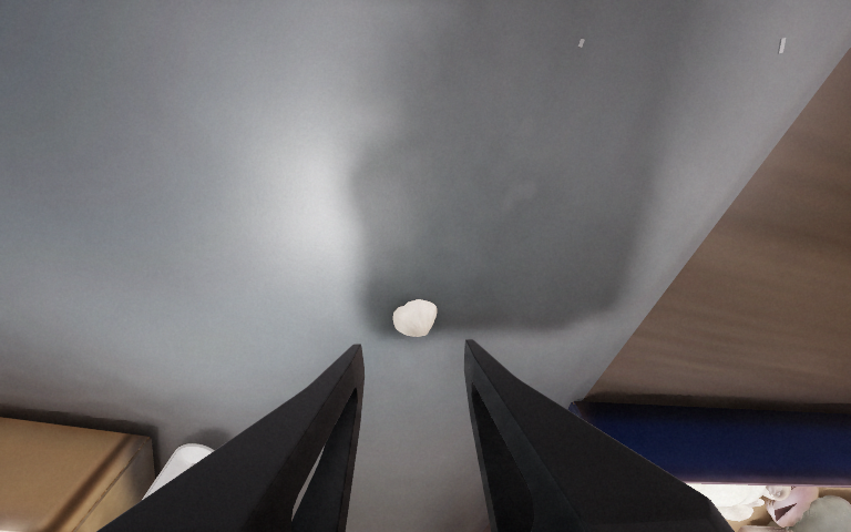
> Planning a pinch grasp on the small white seashell at (424, 314): how wide is it (mm)?
18 millimeters.
> Let me know the depth of the small white seashell at (424, 314). In mm, please.
132 millimeters.
